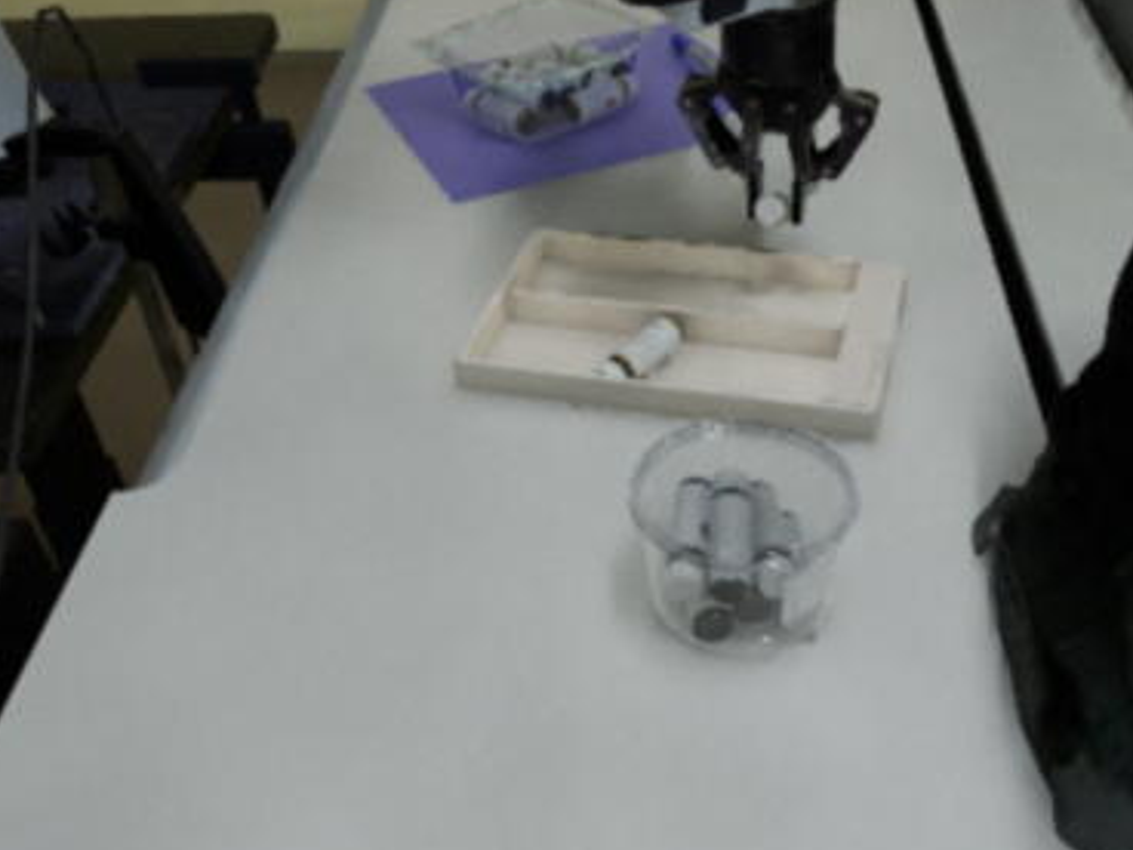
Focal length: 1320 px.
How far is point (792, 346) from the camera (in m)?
0.922
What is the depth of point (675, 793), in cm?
65.5
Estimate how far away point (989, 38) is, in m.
1.327
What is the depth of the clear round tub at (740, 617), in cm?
72.2
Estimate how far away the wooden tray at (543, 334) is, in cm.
94.2
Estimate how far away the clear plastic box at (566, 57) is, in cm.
118.7
